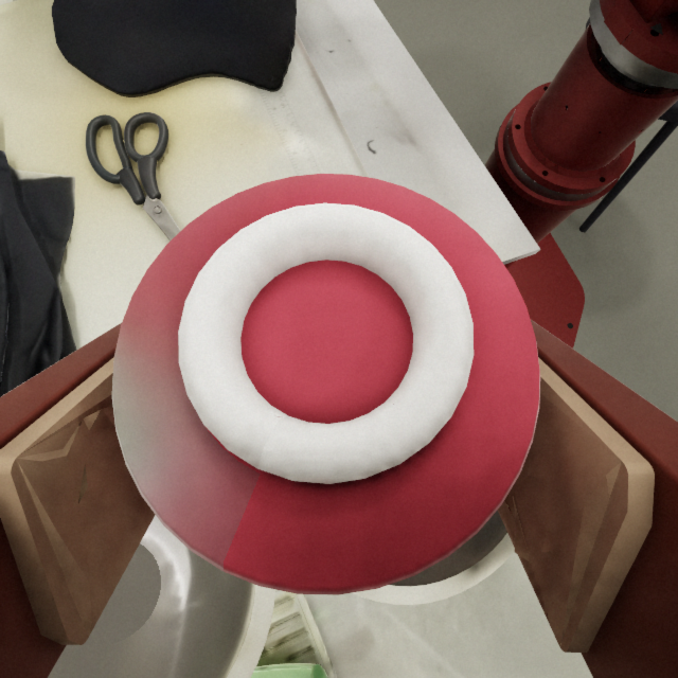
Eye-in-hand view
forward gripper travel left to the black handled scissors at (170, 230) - 280mm.
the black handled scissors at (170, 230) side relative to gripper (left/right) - Left.
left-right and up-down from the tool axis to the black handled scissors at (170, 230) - Left: 142mm, down: 15mm.
